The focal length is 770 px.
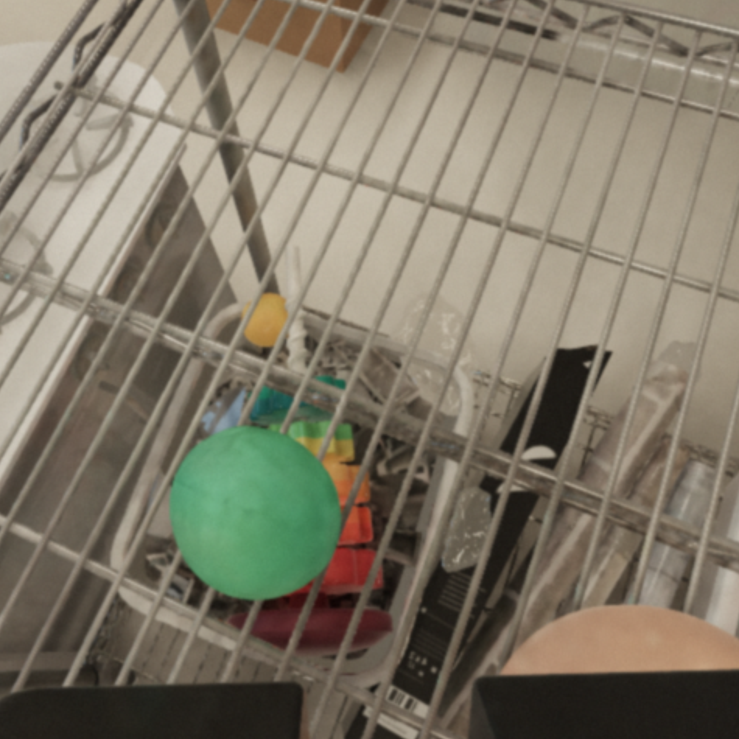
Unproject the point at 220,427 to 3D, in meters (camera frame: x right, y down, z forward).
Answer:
(-0.159, 0.060, 0.808)

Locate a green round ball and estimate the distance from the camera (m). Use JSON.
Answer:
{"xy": [263, 517], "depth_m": 0.280}

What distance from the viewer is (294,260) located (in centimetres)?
82.7

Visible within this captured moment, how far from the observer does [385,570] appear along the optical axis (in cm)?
82.2

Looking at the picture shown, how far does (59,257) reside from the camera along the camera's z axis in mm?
688

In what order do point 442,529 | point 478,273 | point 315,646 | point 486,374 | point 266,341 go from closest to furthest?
point 442,529
point 315,646
point 266,341
point 486,374
point 478,273

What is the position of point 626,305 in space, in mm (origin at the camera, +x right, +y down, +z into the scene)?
(372, -96, 1170)

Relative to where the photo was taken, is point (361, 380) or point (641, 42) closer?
point (641, 42)

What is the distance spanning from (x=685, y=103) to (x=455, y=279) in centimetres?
76.9

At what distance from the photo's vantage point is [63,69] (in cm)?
76.0

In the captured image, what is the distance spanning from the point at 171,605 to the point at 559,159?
1096 millimetres

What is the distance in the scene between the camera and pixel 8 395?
2.117 ft

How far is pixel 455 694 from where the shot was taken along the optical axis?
81.3 cm

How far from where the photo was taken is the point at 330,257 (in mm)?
1200

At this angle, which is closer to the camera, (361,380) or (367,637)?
(367,637)

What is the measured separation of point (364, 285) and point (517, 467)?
85.5 centimetres

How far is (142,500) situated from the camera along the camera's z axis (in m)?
0.797

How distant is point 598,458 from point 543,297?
0.346 meters
